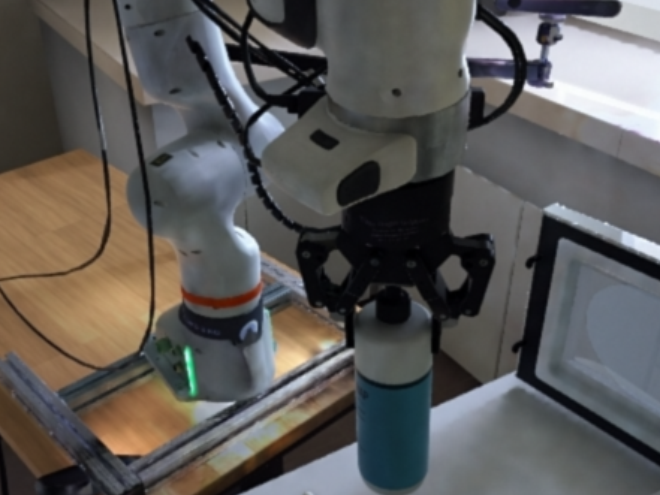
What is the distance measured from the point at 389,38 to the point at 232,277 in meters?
0.651

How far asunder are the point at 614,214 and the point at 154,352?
3.427 feet

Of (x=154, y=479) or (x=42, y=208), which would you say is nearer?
(x=154, y=479)

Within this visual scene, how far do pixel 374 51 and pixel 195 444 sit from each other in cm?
77.0

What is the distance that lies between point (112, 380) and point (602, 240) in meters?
0.727

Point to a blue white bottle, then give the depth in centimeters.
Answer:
[398, 388], 61.6 centimeters

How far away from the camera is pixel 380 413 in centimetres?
63.3

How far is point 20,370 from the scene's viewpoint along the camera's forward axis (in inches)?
47.84

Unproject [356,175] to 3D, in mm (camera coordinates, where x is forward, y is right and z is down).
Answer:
(466, 15, -41)

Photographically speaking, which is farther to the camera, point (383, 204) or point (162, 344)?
point (162, 344)

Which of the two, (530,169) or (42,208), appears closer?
(42,208)

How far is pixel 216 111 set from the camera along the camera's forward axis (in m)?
0.984

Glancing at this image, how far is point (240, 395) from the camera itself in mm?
1136

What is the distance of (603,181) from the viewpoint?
1.743m

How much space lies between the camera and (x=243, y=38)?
0.596m

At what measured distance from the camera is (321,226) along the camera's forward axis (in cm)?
242.2

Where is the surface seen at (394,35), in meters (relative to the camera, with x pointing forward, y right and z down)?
(0.434, 0.034, -0.113)

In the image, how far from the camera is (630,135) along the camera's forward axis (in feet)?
5.257
